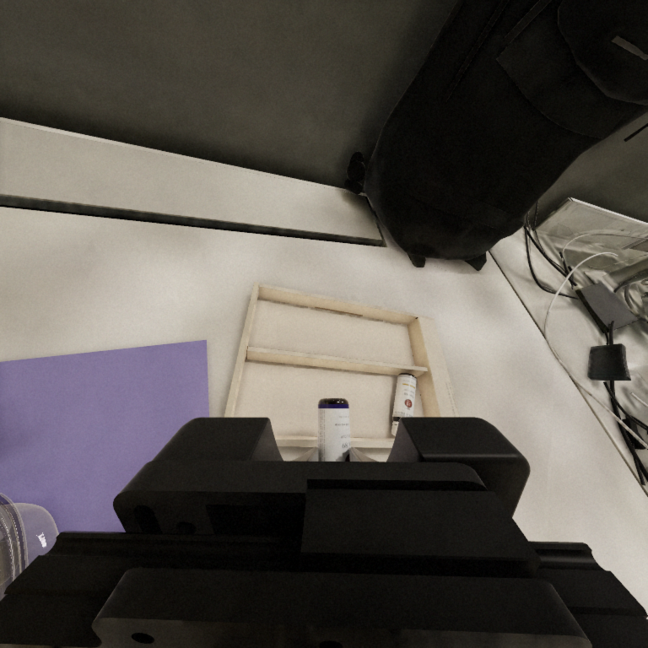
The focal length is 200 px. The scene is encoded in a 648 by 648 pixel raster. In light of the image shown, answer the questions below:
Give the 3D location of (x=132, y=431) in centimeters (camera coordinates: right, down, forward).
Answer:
(-17.2, 9.7, 18.3)

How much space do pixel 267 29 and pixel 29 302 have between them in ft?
1.437

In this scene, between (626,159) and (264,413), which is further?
(626,159)

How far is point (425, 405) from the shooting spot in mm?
278

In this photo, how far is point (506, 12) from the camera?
0.230 meters

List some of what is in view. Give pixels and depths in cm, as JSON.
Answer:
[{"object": "small black adapter", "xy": [606, 361], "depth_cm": 43.2}, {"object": "white bottle", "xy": [402, 405], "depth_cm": 25.1}]

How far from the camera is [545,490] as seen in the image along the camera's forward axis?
0.939ft

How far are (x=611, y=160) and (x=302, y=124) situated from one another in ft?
2.810

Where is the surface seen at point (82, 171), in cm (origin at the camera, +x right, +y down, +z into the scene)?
(-33.4, -21.0, 28.2)

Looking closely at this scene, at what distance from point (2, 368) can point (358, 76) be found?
569mm

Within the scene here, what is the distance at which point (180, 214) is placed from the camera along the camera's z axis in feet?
0.984

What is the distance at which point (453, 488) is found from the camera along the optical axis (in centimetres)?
3.2

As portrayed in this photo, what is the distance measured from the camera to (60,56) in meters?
0.263

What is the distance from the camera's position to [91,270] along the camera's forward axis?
23.2 centimetres

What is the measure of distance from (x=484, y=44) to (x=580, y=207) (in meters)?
0.763

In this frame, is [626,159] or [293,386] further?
[626,159]

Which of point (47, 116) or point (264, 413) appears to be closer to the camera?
point (264, 413)

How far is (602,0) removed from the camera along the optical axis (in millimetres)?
202
